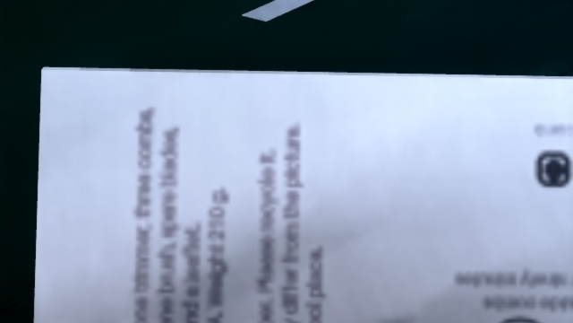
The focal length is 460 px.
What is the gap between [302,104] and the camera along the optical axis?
0.12 metres

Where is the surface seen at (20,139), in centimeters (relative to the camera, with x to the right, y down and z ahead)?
(-8.8, -0.7, 15.0)

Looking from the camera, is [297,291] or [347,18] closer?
[297,291]

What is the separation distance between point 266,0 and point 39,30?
0.249 feet

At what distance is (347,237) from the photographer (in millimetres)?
116

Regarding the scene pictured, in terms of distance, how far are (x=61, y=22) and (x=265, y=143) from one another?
3.47 inches

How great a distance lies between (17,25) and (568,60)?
18.6 centimetres

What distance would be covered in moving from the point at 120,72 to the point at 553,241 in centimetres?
12.0

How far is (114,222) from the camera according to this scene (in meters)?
0.12

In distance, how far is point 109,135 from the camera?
0.12 metres

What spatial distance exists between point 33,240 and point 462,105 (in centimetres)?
13.8

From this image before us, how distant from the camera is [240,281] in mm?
115

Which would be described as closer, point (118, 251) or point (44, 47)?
point (118, 251)

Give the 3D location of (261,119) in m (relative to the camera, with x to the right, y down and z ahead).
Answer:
(-0.006, -0.011, 0.117)

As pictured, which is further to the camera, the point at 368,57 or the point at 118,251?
the point at 368,57

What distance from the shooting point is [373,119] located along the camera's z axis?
4.63 inches

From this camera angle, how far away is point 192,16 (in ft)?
0.50

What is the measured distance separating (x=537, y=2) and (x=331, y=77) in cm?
9.0

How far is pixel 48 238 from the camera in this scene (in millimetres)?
114

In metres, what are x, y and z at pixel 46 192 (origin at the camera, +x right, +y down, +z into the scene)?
(-0.061, 0.008, 0.115)

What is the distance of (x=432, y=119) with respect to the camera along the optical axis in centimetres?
11.8
